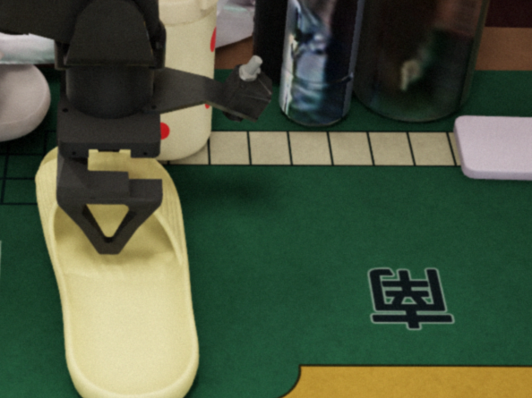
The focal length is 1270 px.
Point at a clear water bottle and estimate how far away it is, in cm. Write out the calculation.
Location: (329, 4)
Opposite edges: (285, 28), (359, 35)
Apparent span = sqrt((359 - 285)^2 + (35 - 28)^2) = 74 px
Real span ≈ 5.7 cm
Distance = focal length * real span / apparent span = 1270 * 5.7 / 74 = 97.8 cm
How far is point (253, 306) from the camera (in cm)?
88.0
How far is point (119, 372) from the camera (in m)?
0.816
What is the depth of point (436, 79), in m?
0.994
